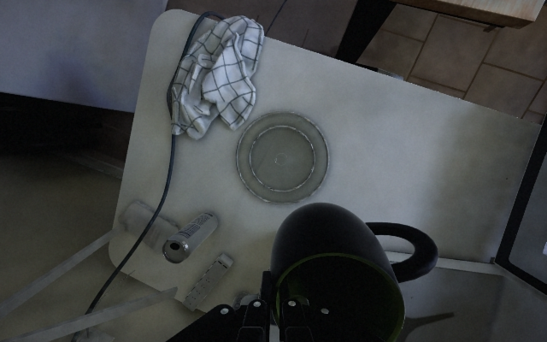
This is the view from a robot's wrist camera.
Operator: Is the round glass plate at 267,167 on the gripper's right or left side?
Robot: Left
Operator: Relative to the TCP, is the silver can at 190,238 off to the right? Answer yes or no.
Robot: No
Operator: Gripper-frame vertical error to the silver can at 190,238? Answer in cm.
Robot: 4.6 centimeters down
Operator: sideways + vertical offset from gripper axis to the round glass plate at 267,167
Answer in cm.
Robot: 1.7 centimeters left / 11.3 centimeters up
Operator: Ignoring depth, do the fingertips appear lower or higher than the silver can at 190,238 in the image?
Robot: Lower
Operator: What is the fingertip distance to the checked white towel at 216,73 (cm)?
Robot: About 42.8 centimeters
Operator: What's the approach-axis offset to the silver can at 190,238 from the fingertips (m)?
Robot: About 0.259 meters
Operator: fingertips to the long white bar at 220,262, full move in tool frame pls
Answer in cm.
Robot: 14.7 centimeters left / 15.1 centimeters down / 38.0 centimeters forward
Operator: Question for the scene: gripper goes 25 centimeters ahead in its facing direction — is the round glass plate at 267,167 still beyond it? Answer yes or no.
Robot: Yes
